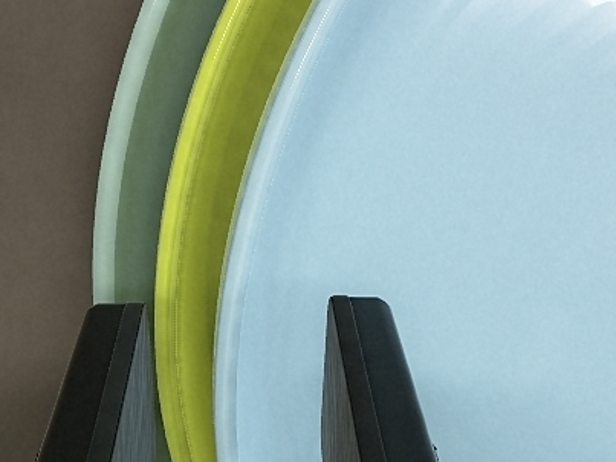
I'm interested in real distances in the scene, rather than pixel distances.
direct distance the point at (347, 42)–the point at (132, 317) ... 0.05 m
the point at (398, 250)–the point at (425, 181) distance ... 0.01 m
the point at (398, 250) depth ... 0.13 m
